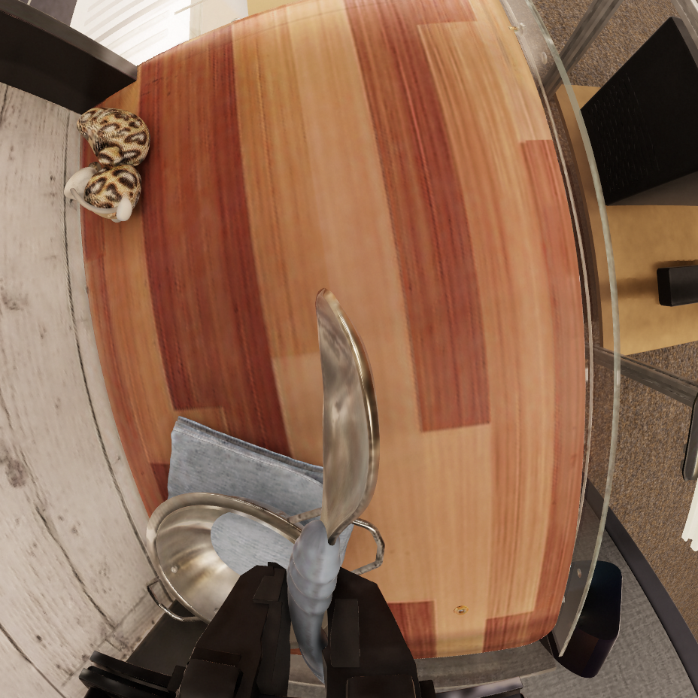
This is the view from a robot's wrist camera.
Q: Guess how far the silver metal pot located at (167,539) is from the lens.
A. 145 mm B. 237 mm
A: A.
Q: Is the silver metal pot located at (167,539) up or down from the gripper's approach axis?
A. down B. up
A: A.
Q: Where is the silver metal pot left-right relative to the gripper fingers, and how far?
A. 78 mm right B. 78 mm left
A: B.
